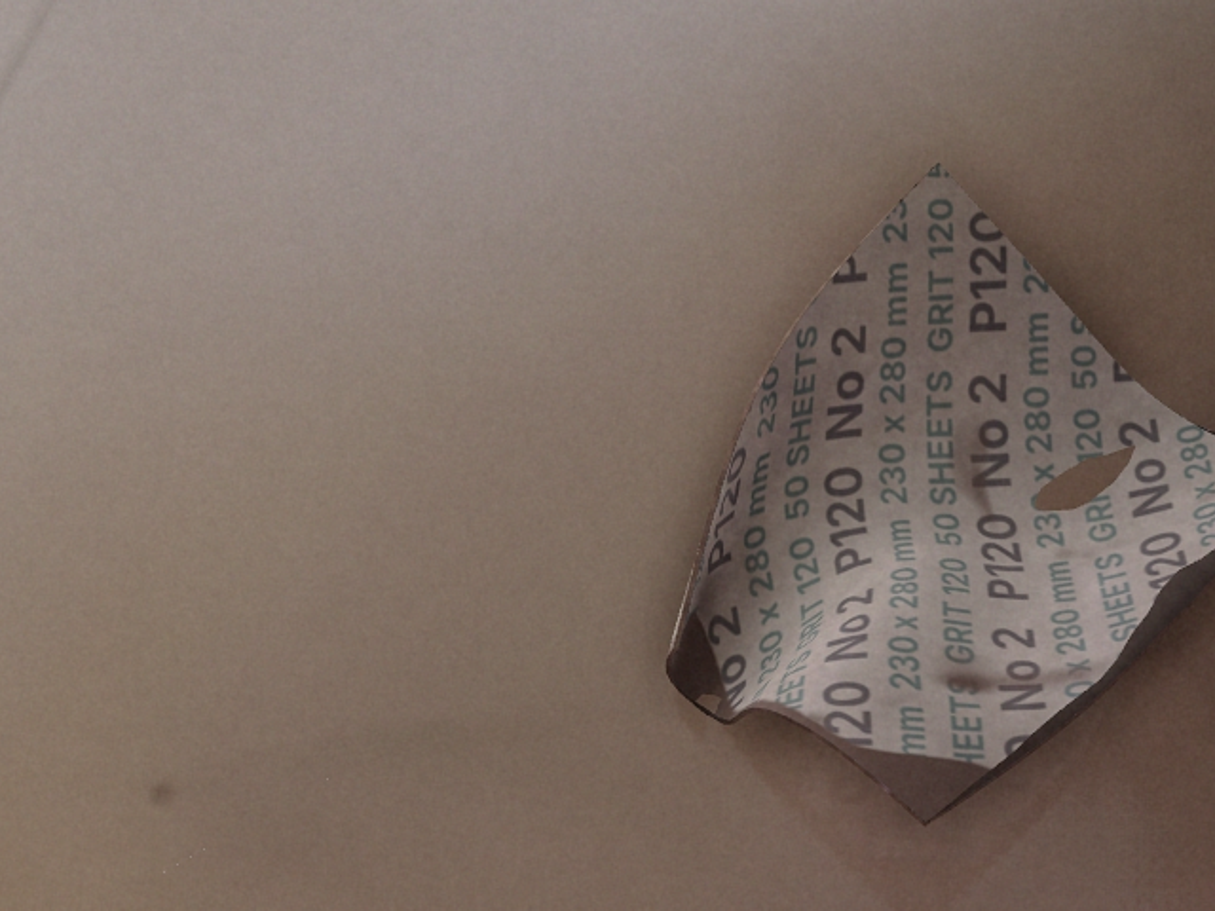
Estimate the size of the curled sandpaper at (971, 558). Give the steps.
Real size ~ 8.2 cm
Edge pixels: (755, 386), (1121, 677)
Size in pixels = sqrt((1121 - 755)**2 + (677 - 386)**2) = 468 px
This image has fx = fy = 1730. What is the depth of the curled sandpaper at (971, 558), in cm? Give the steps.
Distance from the camera = focal length * real size / size in pixels = 1730 * 8.2 / 468 = 30.3 cm
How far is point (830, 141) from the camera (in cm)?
37.4
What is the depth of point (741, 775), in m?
0.307
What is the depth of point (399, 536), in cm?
33.9
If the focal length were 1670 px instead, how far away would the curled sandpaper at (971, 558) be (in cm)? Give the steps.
Distance from the camera = focal length * real size / size in pixels = 1670 * 8.2 / 468 = 29.3 cm
